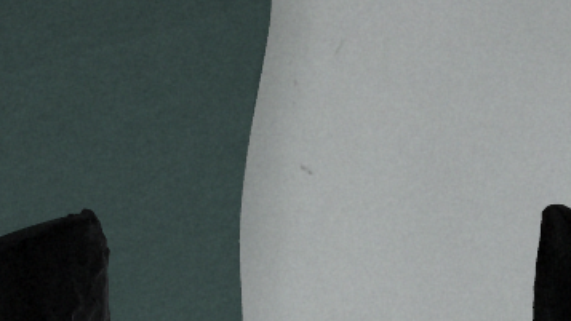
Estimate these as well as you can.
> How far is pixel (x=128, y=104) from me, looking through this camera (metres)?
roughly 0.231 metres
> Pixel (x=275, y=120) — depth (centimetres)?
roughly 31.0 centimetres
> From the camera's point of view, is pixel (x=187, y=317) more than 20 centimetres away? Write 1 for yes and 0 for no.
1
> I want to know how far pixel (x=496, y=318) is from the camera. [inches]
roughly 15.1 inches
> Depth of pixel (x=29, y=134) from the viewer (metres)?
roughly 0.220 metres
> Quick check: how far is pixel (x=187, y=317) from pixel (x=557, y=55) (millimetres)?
roughly 241 millimetres
